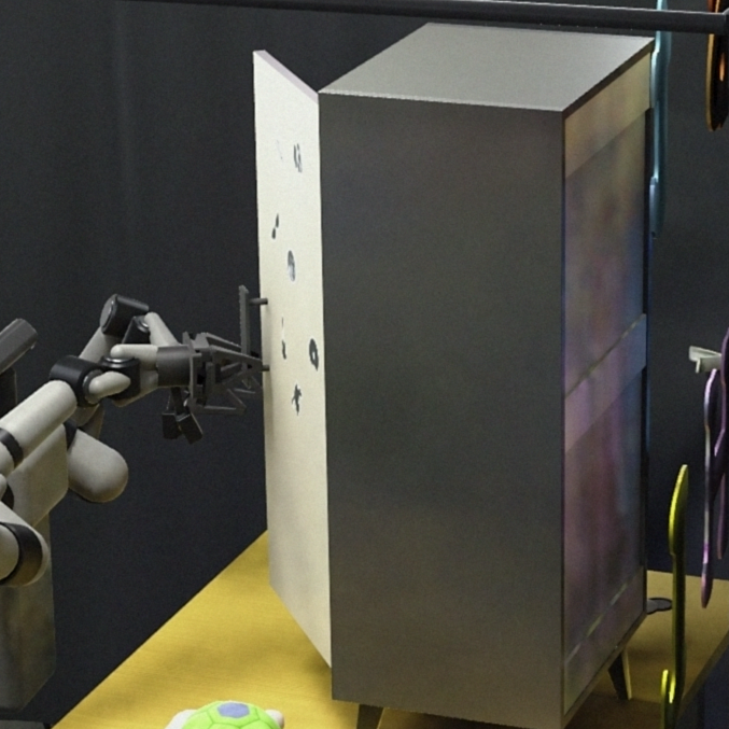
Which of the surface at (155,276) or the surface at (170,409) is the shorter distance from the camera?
the surface at (170,409)
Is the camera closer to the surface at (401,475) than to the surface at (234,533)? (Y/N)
Y
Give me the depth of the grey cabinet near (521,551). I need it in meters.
roughly 4.2 metres
